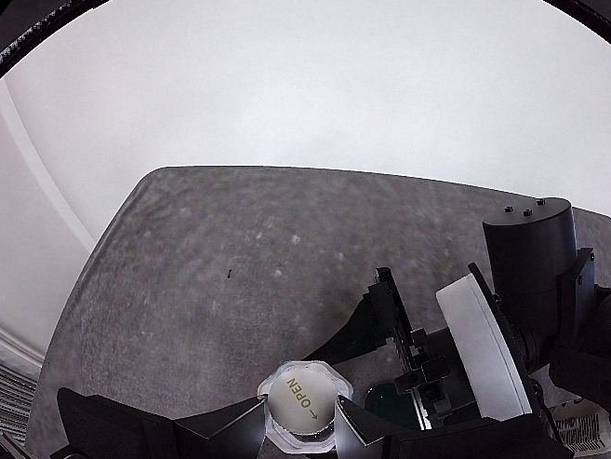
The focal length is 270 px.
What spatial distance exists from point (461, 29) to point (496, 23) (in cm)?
6.6

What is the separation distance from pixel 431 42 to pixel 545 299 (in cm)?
42.2

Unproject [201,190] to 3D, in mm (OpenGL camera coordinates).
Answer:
(-219, 83, -544)

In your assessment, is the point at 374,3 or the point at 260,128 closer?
the point at 374,3

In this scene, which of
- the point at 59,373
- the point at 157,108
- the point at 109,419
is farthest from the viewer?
the point at 157,108

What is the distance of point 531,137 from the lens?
404 mm

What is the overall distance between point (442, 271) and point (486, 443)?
0.404 m

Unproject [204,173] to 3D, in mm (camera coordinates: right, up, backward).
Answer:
(-230, 127, -583)

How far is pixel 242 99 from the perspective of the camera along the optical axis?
476 mm

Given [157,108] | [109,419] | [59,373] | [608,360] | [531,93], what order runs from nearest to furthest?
[109,419] → [608,360] → [59,373] → [531,93] → [157,108]

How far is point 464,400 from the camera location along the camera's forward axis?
119 mm

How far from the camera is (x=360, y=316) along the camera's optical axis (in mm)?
168

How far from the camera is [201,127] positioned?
1.742 feet

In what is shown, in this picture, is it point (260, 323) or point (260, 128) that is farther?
point (260, 128)

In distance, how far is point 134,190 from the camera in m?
0.569

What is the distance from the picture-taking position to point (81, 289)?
0.392 meters

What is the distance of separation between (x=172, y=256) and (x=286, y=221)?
210 mm

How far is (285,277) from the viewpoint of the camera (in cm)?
39.7

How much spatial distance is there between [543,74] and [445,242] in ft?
1.258

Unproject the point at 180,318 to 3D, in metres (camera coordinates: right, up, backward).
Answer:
(-0.184, -0.127, -0.357)

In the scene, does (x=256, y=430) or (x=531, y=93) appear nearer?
(x=256, y=430)

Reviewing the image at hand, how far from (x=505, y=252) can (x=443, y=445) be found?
13.1cm

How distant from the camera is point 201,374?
30.3cm
